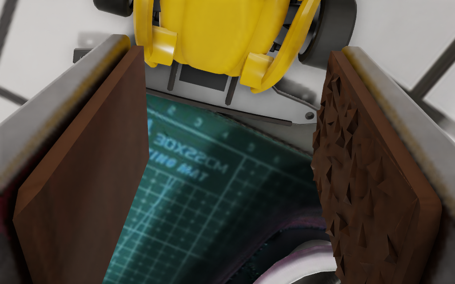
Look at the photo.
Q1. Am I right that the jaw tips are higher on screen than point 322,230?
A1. yes

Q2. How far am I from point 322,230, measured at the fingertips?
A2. about 0.097 m

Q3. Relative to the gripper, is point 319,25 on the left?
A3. no

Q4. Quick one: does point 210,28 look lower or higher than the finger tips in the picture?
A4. higher

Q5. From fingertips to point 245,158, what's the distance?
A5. about 0.066 m

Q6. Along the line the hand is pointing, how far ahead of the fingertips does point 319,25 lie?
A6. about 0.033 m

